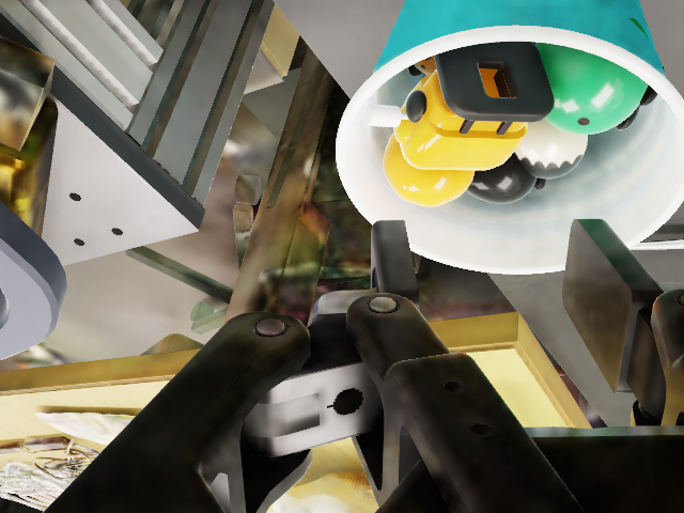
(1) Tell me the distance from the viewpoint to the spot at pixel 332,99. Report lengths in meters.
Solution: About 1.049 m.
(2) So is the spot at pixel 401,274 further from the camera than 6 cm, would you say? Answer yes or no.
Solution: yes
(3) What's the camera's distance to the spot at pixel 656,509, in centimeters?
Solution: The camera is 8.7 cm from the spot at pixel 656,509.
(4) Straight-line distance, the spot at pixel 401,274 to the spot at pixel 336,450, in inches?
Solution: Roughly 22.2 in in a straight line.
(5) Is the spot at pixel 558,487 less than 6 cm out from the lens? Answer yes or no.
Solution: no
